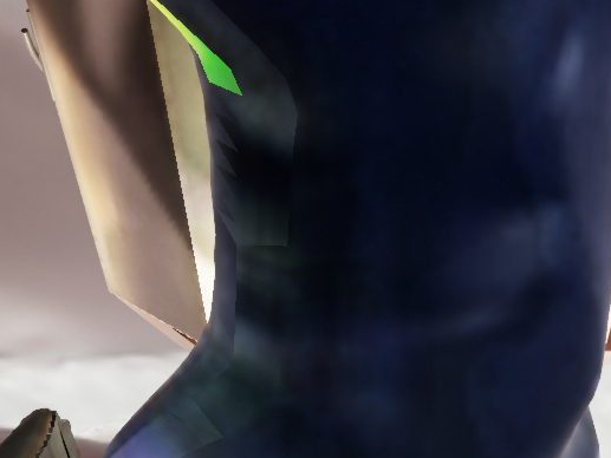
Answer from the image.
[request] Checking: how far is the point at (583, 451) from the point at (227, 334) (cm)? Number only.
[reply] 4.2
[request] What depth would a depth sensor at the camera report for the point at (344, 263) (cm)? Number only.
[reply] 5.3
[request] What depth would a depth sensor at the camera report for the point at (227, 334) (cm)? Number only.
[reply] 6.8
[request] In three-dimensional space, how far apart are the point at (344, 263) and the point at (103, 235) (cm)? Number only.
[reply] 10.7
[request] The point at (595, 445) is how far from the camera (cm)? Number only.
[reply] 8.7
